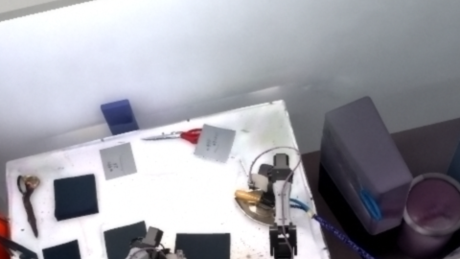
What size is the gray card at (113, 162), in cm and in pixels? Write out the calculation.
Physical size: about 13.2 cm
Edge pixels: (102, 165), (134, 157)
Apparent size = sqrt((134 - 102)^2 + (165 - 157)^2) = 33 px
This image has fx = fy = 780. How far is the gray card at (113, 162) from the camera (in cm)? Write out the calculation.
Depth = focal length * physical size / apparent size = 780 * 13.2 / 33 = 312.0 cm
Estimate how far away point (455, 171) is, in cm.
367.8
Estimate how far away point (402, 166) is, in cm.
312.5
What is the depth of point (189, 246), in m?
3.038
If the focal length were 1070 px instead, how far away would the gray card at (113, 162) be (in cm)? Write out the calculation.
Depth = focal length * physical size / apparent size = 1070 * 13.2 / 33 = 428.0 cm
